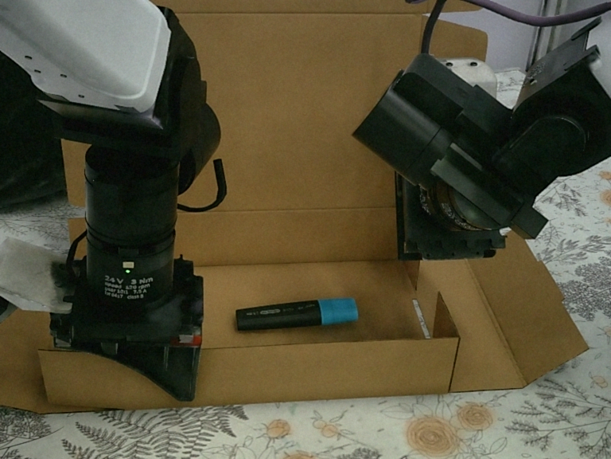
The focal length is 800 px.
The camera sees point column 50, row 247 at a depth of 79 cm.
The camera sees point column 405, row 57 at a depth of 69 cm.
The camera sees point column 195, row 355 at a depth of 56 cm.
